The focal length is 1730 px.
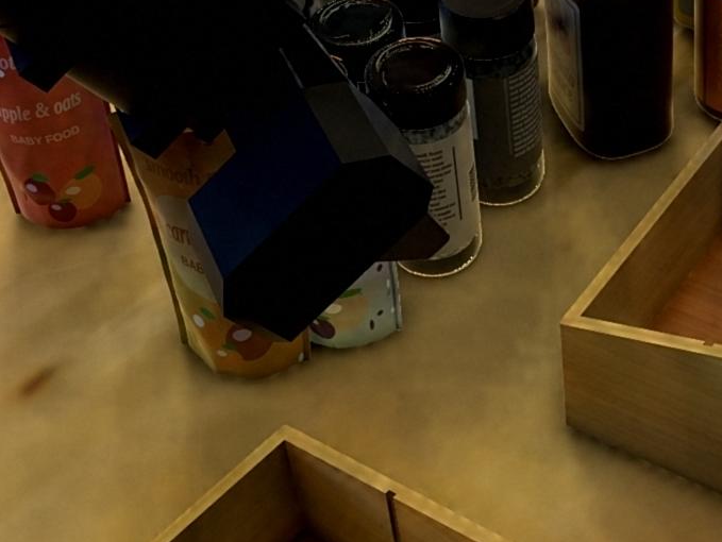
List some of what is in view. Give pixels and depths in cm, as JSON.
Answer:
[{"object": "dark condiment bottle", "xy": [631, 2], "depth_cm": 80.1}]

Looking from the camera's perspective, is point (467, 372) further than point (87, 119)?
No

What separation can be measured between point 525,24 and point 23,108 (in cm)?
24.1

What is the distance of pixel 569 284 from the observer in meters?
0.81

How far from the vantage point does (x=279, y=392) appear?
78.9 centimetres

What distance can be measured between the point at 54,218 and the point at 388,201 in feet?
1.55

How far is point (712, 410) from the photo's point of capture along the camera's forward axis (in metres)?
0.69

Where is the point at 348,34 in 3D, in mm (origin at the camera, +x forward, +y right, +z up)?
(785, -6, 108)

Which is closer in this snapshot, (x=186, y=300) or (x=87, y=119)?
(x=186, y=300)

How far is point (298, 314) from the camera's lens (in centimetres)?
45.0

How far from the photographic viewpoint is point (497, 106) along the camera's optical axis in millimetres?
810

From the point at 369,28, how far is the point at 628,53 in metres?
0.13

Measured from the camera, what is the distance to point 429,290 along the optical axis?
823 mm

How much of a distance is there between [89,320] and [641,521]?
28.7 centimetres

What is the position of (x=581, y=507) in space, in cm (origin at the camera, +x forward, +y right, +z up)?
(72.4, 9.2, -9.9)

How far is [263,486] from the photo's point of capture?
688mm

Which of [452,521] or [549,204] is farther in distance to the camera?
[549,204]

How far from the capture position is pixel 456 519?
0.63 metres
